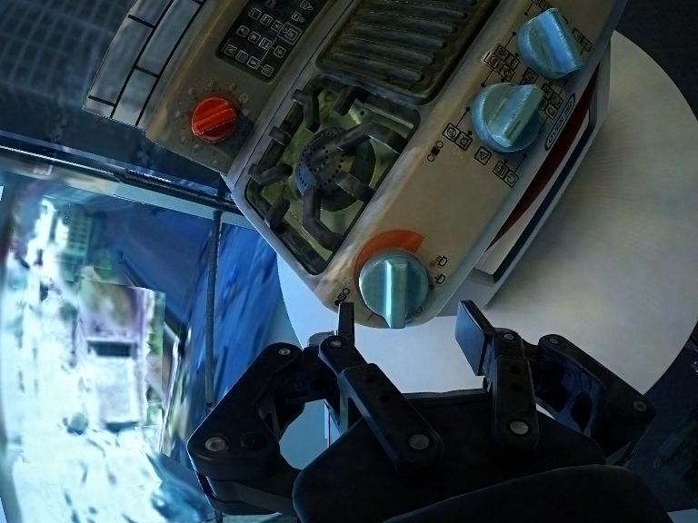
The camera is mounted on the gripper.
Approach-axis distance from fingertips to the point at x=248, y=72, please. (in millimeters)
approximately 148 mm
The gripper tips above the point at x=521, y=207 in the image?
no
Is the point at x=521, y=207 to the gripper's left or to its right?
right
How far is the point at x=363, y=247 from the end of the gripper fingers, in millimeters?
approximately 49 mm
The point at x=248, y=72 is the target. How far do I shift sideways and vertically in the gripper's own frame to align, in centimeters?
left 12.0 cm, up 16.5 cm
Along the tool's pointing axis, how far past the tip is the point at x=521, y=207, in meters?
approximately 0.072 m
